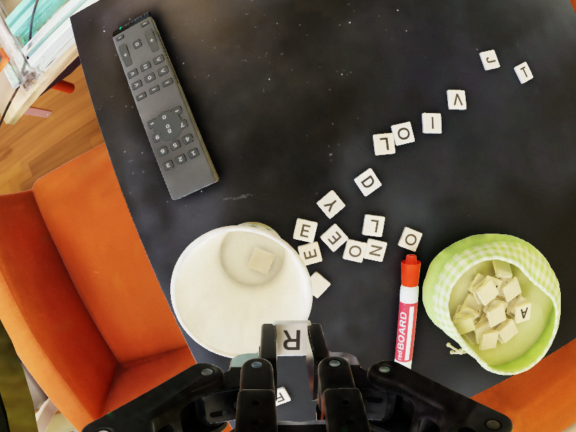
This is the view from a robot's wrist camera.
Prompt: Can you estimate how far the spot at pixel (12,118) is from the dark grey remote control at pixel (196,163)?
Response: 0.38 m

Prompt: How much distance separates the camera from the dark grey remote control at pixel (196,163)?
Response: 0.29 m

Prompt: Could you figure out which of the white patterned cup at pixel (238,295) and the spot at pixel (12,118) is farther away?
Response: the spot at pixel (12,118)

Prompt: The spot at pixel (25,301) and the spot at pixel (538,63): which one is nearer to the camera?
Response: the spot at pixel (538,63)

Prompt: I need to know if the spot at pixel (113,51) is closer than 0.7 m to the camera. Write 1 for yes and 0 for no.
Response: 1

